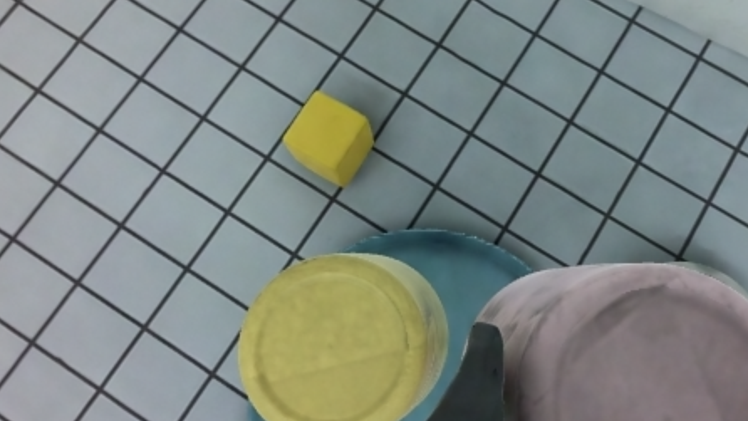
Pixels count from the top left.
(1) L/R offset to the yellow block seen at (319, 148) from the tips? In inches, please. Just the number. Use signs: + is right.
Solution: -4.6
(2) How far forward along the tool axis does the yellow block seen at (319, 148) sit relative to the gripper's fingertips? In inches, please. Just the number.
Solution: 6.7
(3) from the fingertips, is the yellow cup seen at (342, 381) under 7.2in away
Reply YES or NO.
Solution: YES.
